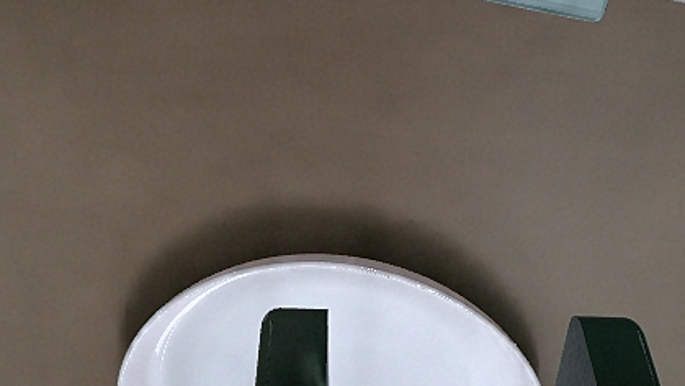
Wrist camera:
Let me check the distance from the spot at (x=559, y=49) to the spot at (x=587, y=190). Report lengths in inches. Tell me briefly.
~2.3 inches
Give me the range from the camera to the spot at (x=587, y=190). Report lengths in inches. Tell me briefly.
12.2 inches.
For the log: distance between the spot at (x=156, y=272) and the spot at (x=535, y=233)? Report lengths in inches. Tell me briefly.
~6.2 inches
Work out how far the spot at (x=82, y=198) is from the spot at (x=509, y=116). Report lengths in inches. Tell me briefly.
Around 6.8 inches.
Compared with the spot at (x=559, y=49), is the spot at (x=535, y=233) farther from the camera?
Yes
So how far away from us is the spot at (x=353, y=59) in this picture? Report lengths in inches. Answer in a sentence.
The camera is 11.4 inches from the spot at (x=353, y=59).
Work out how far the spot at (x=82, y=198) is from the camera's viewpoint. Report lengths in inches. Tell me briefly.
13.3 inches, roughly.
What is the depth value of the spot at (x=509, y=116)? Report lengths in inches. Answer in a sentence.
It's roughly 11.6 inches from the lens.
